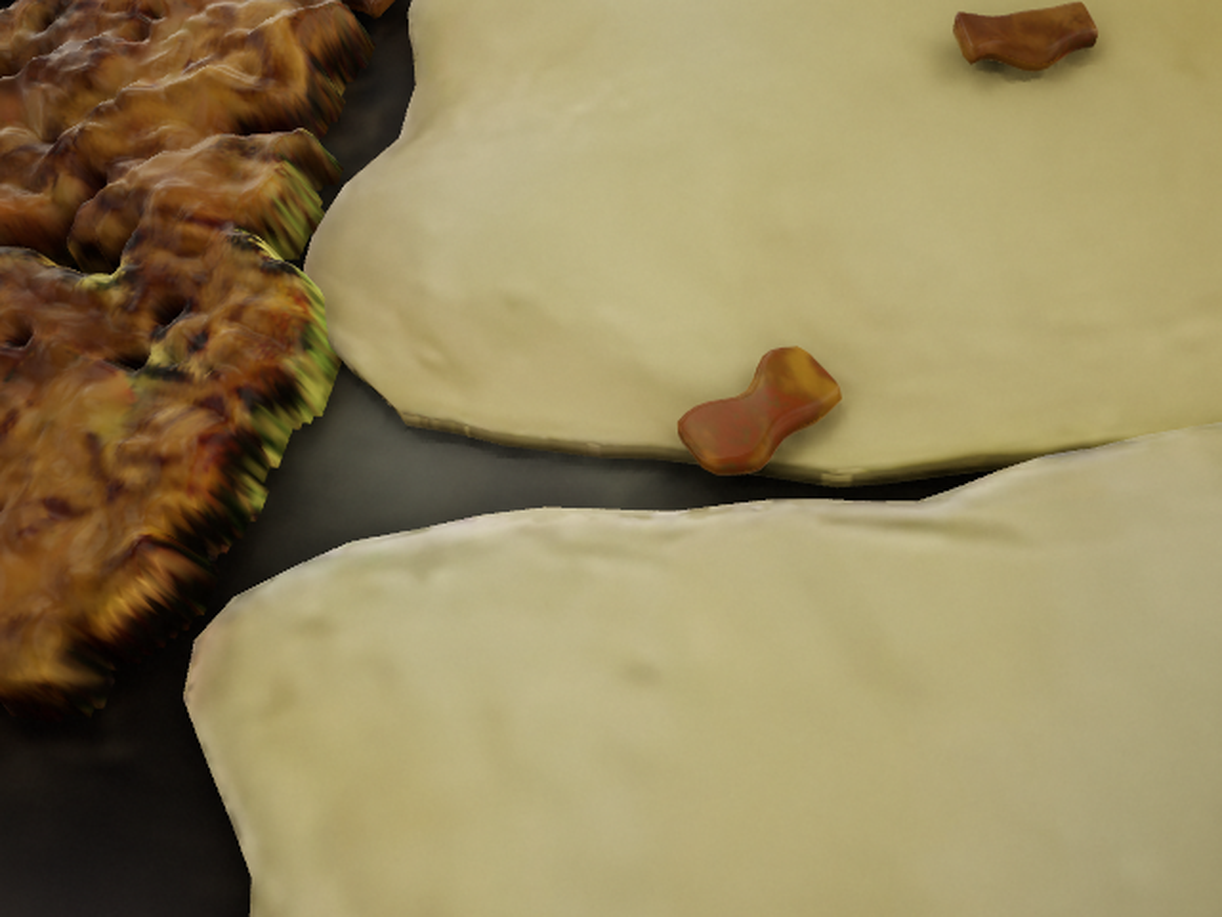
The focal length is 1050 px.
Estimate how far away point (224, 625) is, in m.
0.21
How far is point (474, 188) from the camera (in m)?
0.26
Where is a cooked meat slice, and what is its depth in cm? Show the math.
Pixel: (797, 379)
Endpoints: (697, 462), (818, 363)
Apparent span = sqrt((818 - 697)^2 + (462 - 363)^2) = 156 px
Real span: about 3.2 cm
Depth = focal length * real span / apparent span = 1050 * 3.2 / 156 = 21.5 cm
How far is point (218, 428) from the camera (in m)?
0.22
